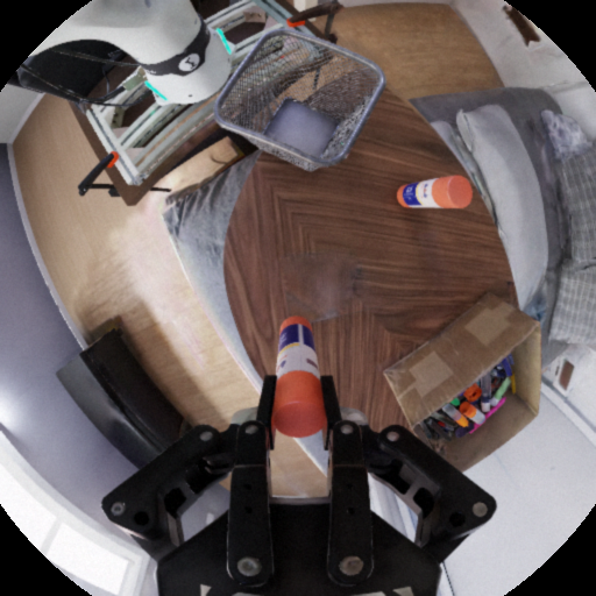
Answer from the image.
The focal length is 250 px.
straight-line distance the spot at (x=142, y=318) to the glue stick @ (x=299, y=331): 1623 mm.
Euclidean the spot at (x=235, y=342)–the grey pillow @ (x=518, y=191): 1089 mm.
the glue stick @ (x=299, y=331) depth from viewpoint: 177 mm.
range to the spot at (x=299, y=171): 244 mm.
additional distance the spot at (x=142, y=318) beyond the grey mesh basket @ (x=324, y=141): 1198 mm.
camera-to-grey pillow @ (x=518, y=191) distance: 480 mm.
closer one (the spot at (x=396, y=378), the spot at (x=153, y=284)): The spot at (x=396, y=378).
